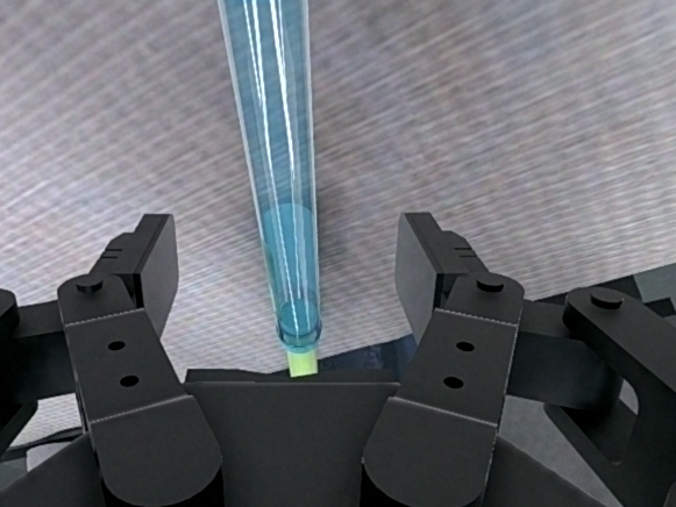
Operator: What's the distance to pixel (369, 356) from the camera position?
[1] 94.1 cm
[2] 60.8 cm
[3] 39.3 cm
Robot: [2]
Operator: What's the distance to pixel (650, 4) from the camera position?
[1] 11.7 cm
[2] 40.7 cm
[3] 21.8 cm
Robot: [3]
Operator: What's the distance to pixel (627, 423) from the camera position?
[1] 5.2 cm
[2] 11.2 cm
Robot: [2]
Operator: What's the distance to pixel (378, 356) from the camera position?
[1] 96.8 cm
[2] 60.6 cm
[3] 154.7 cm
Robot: [2]
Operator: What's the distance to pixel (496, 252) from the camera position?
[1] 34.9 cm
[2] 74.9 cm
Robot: [1]
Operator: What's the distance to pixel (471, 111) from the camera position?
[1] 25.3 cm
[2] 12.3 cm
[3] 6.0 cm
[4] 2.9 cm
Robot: [1]
